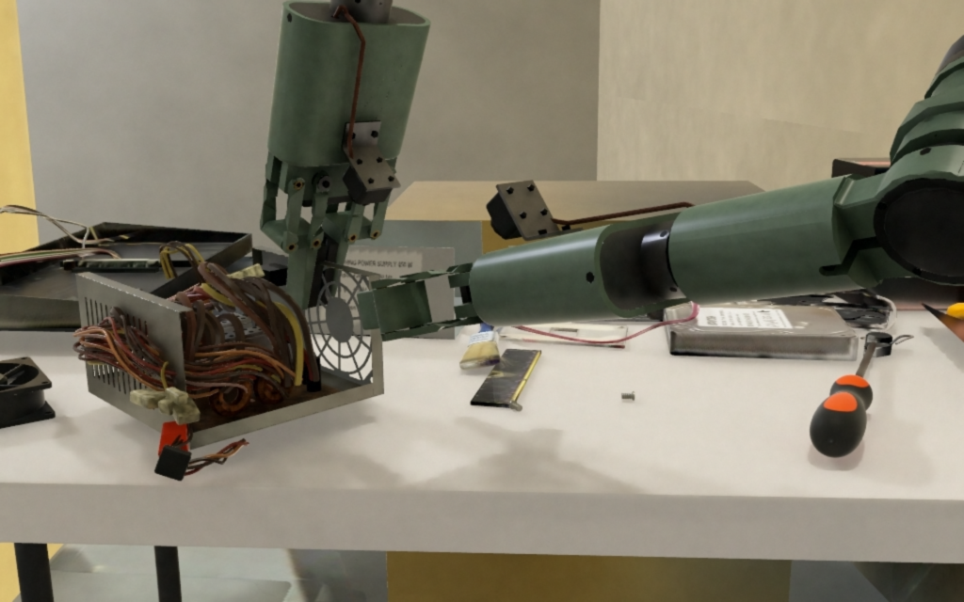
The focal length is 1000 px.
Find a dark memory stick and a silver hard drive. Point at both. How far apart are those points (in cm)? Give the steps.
Dark memory stick: at (510, 372), depth: about 76.2 cm
Silver hard drive: at (822, 324), depth: about 82.5 cm
Offset across the image: about 26.2 cm
Depth offset = 82.5 - 76.2 = 6.3 cm
Straight-line distance = sqrt(offset across the image^2 + depth offset^2) = sqrt(26.2^2 + 6.3^2) = 26.9 cm
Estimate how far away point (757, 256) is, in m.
0.42
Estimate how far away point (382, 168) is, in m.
0.64
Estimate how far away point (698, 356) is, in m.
0.81
